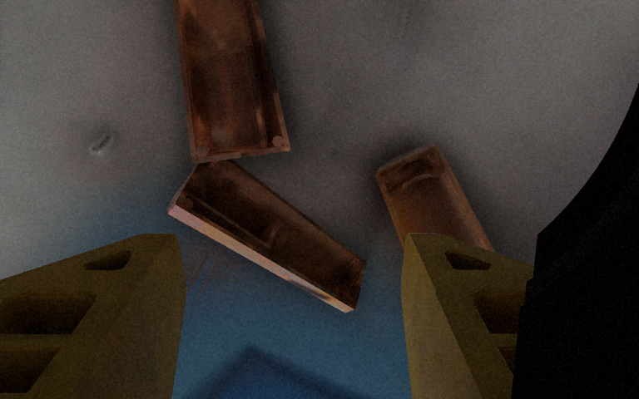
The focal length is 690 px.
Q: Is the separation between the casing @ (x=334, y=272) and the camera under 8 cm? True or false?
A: False
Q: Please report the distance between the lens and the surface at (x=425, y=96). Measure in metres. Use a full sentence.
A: The z-distance from the camera to the surface at (x=425, y=96) is 0.157 m.
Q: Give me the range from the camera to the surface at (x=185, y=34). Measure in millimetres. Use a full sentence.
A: The surface at (x=185, y=34) sits 146 mm from the camera.
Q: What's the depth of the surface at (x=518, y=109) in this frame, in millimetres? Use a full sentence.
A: Along the camera's viewing axis, the surface at (x=518, y=109) is 158 mm out.
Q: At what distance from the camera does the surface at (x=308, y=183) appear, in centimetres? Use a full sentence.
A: The camera is separated from the surface at (x=308, y=183) by 16.3 cm.
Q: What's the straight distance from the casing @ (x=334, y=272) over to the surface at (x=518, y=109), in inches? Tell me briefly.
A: Straight-line distance, the casing @ (x=334, y=272) to the surface at (x=518, y=109): 2.3 in.
